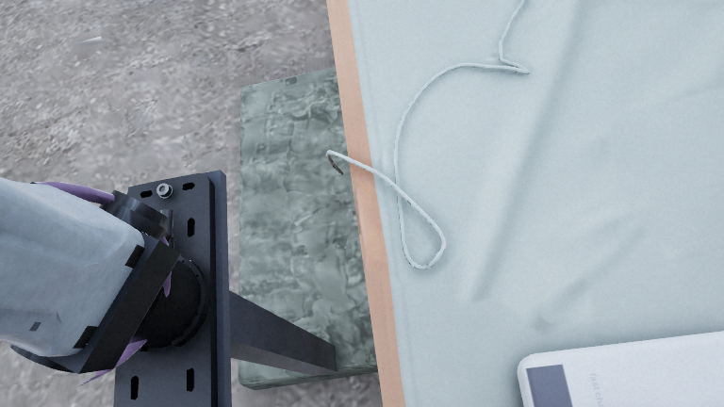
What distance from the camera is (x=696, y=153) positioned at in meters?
0.359

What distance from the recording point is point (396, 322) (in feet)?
1.143

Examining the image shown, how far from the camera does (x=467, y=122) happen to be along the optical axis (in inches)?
15.60

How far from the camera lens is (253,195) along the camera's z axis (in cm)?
101.3

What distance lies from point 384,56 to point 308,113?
0.670 metres

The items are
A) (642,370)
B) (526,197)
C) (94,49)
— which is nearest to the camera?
(642,370)

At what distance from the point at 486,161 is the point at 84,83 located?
4.312ft

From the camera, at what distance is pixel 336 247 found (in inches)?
36.55

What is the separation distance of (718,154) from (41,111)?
4.856 ft

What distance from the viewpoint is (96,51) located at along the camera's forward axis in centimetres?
140.5

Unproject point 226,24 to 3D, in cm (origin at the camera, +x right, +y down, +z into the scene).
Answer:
(-36.3, -48.2, 136.0)

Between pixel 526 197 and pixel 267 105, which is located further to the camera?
pixel 267 105

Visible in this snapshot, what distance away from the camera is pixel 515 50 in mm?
413

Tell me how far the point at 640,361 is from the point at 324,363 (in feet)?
1.727

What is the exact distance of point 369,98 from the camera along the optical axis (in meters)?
0.418

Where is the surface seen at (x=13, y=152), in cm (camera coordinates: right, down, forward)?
(-88.2, -13.0, 128.2)

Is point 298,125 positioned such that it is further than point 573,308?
Yes
